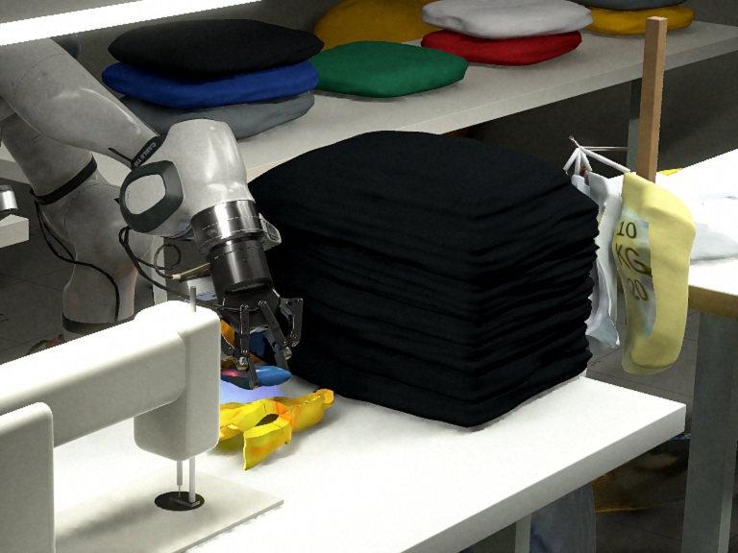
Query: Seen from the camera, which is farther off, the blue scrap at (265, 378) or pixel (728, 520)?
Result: Pixel (728, 520).
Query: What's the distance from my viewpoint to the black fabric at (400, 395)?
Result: 9.1 feet.
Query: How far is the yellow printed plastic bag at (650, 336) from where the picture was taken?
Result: 10.6 feet.
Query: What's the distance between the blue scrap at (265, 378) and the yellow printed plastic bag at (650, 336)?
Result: 2.7 feet.
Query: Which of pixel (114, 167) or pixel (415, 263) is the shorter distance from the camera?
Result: Pixel (415, 263).
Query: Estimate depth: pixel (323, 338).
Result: 9.3 feet.
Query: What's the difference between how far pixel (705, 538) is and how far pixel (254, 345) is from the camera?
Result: 2.1 feet.
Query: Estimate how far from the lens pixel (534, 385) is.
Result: 9.3 feet.
